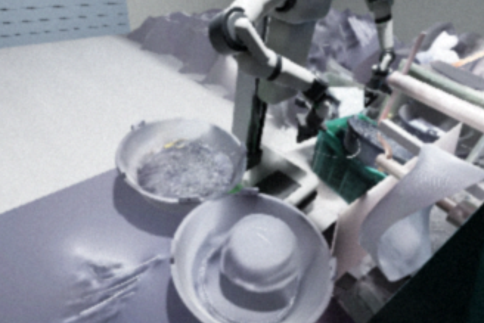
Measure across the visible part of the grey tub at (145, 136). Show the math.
Real size: about 38.1 cm
Edge pixels: (115, 164), (246, 164)
Size in pixels = 246 - 115 = 131 px
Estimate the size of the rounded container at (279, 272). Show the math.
Real size: about 21.7 cm
Edge pixels: (261, 213), (261, 292)
Size in pixels = 292 - 213 = 79 px
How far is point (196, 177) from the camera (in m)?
0.956
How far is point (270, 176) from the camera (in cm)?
139.3
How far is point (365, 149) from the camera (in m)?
1.363
